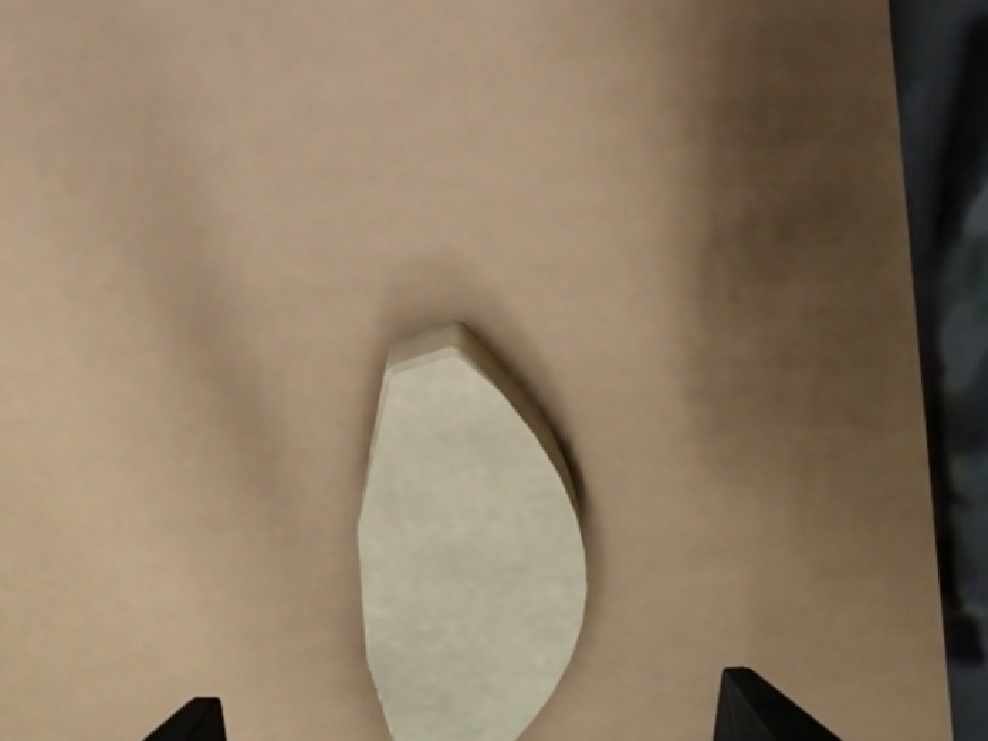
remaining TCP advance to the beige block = 1.0 inches
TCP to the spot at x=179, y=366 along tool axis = 1.4 inches
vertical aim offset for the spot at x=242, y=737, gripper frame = down 1.4 inches
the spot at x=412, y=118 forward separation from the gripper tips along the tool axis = 1.4 inches
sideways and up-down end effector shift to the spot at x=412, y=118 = left 0.2 inches, up 2.4 inches
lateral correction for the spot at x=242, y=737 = left
